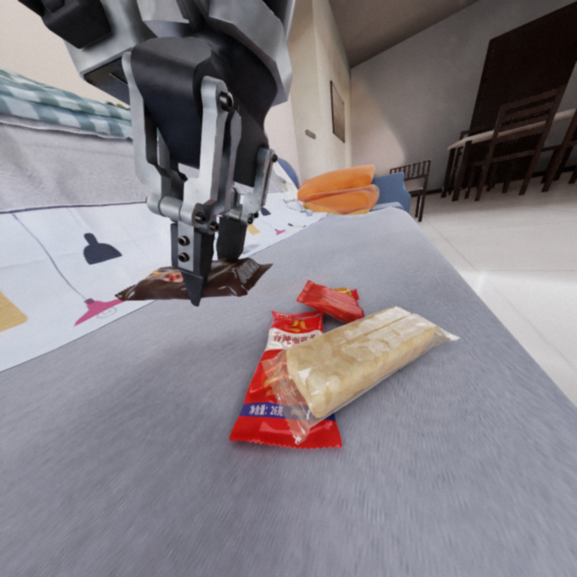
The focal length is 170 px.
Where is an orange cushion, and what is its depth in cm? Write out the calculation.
Location: (314, 201)
Edges: (305, 209), (378, 197)
Apparent span = sqrt((378 - 305)^2 + (209 - 197)^2) = 74 px
Actual span ≈ 43.5 cm
Depth = focal length * actual span / apparent span = 170 * 43.5 / 74 = 99.9 cm
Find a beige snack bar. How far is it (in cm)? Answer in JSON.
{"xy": [317, 373], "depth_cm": 9.6}
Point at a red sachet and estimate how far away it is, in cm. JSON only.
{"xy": [327, 300], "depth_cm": 18.2}
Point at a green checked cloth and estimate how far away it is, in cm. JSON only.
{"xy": [46, 112], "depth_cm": 35.1}
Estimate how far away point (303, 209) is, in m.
1.077
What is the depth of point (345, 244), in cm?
45.7
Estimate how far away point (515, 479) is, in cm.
7.2
